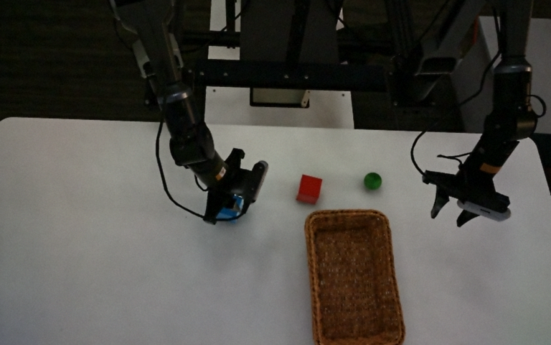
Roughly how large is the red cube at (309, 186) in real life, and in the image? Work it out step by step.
Physical size ≈ 6.6 cm
Opposite edges: (306, 202), (312, 176)
Apparent size = √((312 − 306)² + (202 − 176)²) = 27 px
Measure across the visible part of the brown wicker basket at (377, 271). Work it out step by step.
Physical size ≈ 18.7 cm
Opposite edges: (310, 281), (395, 274)
Apparent size = √((395 − 310)² + (281 − 274)²) = 85 px
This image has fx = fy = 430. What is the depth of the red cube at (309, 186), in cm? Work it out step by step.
Distance from the camera = focal length × physical size ÷ apparent size = 430 × 6.6 ÷ 27 = 105.1 cm
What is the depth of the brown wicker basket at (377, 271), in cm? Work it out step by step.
Distance from the camera = focal length × physical size ÷ apparent size = 430 × 18.7 ÷ 85 = 94.6 cm
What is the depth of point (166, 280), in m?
0.941
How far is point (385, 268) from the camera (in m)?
0.945
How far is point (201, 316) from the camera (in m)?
0.917
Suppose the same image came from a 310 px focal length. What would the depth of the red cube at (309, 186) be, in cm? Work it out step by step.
Distance from the camera = focal length × physical size ÷ apparent size = 310 × 6.6 ÷ 27 = 75.8 cm
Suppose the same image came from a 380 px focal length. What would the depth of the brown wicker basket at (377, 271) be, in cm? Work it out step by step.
Distance from the camera = focal length × physical size ÷ apparent size = 380 × 18.7 ÷ 85 = 83.6 cm
